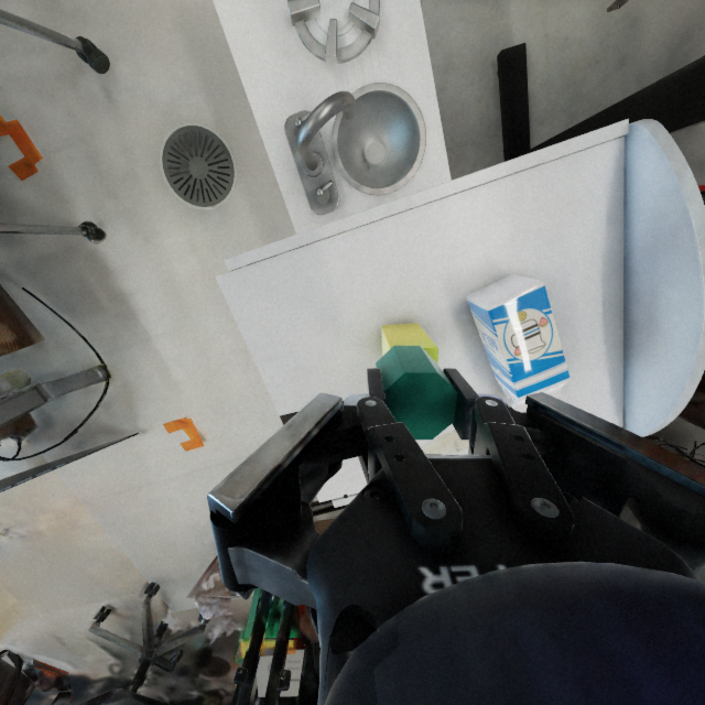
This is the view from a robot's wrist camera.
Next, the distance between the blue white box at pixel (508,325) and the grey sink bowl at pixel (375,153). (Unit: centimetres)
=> 53.1cm
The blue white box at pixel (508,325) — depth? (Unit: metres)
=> 0.199m
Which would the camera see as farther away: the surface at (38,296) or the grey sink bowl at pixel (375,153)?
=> the surface at (38,296)
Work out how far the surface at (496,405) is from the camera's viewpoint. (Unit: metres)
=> 0.119m
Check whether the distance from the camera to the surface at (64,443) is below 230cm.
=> yes
